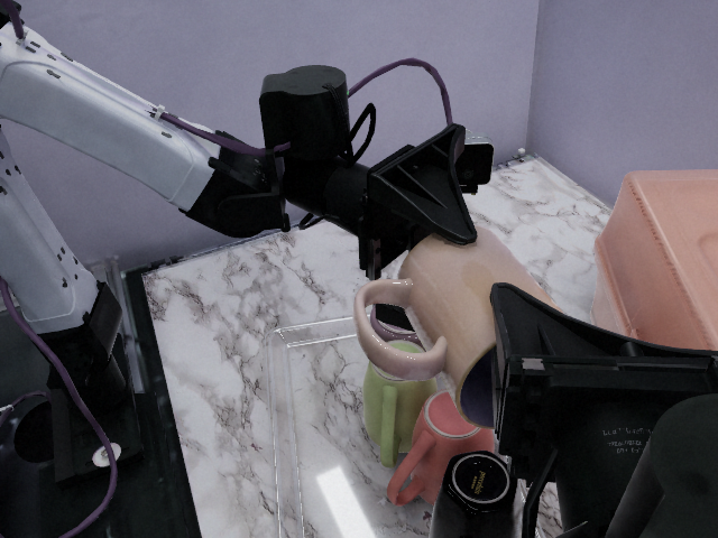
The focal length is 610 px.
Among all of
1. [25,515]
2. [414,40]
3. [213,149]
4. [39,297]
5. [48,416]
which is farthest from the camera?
[414,40]

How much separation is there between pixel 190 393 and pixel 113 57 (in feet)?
1.452

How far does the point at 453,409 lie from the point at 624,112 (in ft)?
1.907

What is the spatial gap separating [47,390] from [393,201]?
56.4cm

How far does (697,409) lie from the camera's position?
0.174 metres

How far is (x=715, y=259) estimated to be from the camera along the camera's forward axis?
54.1 centimetres

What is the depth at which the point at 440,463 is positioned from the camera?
1.824ft

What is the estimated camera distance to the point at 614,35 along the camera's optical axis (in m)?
0.878

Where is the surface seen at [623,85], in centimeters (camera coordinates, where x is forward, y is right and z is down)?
(88.8, 38.6, -26.8)

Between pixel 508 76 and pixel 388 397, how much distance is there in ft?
2.287

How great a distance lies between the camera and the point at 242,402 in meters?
0.718

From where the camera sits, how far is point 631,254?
0.623 m

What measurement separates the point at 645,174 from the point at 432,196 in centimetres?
34.8

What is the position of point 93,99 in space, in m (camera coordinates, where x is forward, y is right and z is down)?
(0.461, -0.201, -0.129)

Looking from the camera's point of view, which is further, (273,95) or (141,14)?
(141,14)

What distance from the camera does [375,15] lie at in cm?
90.1

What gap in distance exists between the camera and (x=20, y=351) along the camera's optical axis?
31.82 inches

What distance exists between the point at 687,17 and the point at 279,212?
598 mm

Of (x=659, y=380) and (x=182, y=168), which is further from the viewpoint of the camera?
(x=182, y=168)

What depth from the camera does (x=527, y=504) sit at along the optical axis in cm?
26.0

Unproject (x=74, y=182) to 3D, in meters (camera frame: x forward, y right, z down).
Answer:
(0.850, -0.398, -0.122)

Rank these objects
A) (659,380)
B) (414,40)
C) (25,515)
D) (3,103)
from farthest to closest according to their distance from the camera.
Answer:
(414,40)
(25,515)
(3,103)
(659,380)

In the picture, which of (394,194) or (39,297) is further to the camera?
(39,297)
